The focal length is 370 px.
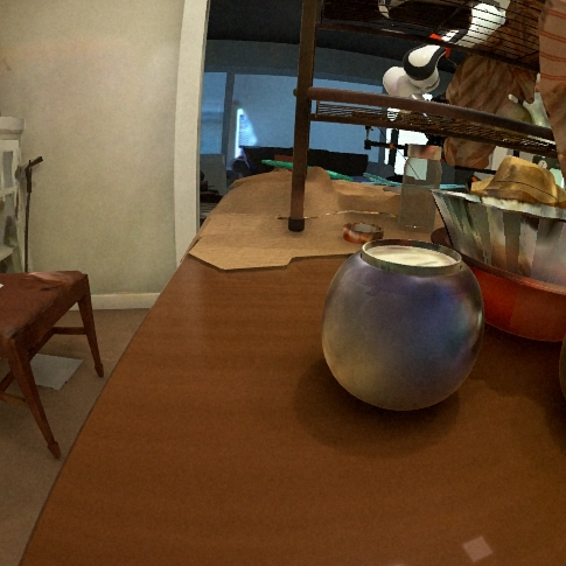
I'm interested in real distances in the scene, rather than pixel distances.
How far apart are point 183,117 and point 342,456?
1.868 metres

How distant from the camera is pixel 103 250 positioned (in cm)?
184.0

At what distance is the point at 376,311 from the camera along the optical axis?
4.51 inches

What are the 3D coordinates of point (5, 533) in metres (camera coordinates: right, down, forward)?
(-0.760, 0.662, 0.628)

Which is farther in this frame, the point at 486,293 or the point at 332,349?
the point at 486,293

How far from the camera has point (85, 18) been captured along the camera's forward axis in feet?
4.499

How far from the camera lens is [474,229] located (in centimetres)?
17.1

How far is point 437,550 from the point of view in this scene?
0.075 metres

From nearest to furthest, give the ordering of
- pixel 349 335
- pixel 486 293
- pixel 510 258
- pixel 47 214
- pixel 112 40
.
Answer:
pixel 349 335 < pixel 510 258 < pixel 486 293 < pixel 112 40 < pixel 47 214

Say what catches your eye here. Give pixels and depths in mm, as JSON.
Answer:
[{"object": "clear jar", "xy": [423, 165], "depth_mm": 380}, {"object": "dark metal rack", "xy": [308, 35], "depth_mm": 306}, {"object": "candle holder", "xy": [410, 343], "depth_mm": 110}]

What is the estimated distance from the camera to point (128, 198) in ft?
5.820

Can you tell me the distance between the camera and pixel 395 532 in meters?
0.082

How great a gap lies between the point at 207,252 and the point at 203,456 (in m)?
0.220

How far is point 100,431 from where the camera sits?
11.6 centimetres

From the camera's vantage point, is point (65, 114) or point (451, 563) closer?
point (451, 563)

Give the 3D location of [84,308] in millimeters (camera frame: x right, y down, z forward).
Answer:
(-726, 96, 1216)

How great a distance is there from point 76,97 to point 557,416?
82.44 inches

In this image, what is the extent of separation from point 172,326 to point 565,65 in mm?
471
